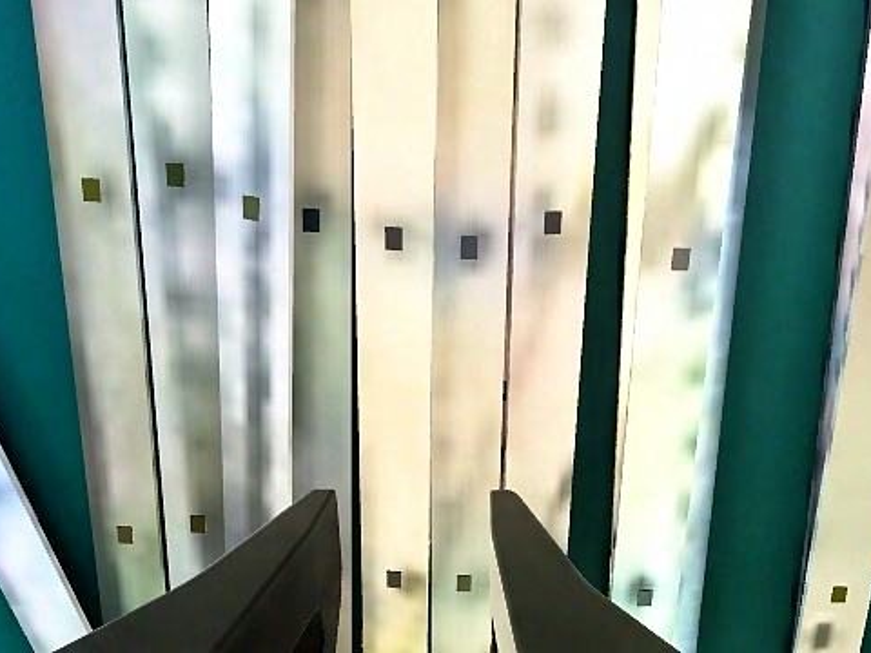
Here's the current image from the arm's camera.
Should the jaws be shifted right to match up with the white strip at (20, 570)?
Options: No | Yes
No
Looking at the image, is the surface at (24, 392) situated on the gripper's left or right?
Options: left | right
left
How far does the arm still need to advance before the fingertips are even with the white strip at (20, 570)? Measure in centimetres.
1.2 cm.
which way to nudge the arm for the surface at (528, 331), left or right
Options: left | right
right
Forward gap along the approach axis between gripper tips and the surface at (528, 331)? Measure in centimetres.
1.1 cm.
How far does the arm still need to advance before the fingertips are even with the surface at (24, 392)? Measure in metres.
0.017 m.
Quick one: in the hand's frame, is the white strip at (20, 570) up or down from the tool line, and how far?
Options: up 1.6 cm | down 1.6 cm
down 1.6 cm
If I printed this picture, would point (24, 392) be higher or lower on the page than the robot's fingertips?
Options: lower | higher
higher
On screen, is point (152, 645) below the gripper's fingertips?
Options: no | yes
yes
